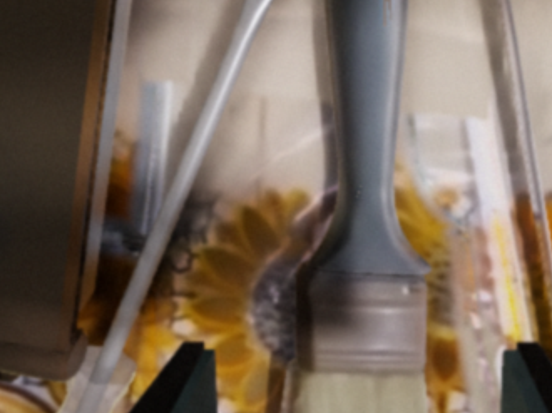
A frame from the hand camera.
The scene depth at the spot at (22, 224) is 16.5cm.
Measured from the camera, the spot at (66, 79) is 15.2cm away.
The spot at (37, 186) is at a depth of 16.2cm.
The segment joining the spot at (66, 79) and the spot at (395, 111) has a length of 8.5cm.
Along the camera's viewing axis, the spot at (0, 67) is 15.4cm out.
The spot at (395, 111) appears at a camera distance of 16.3cm.
From the viewpoint of this photo, the spot at (27, 318) is 17.3cm away.
The spot at (0, 67) lies at a distance from the spot at (71, 42) of about 1.9cm.
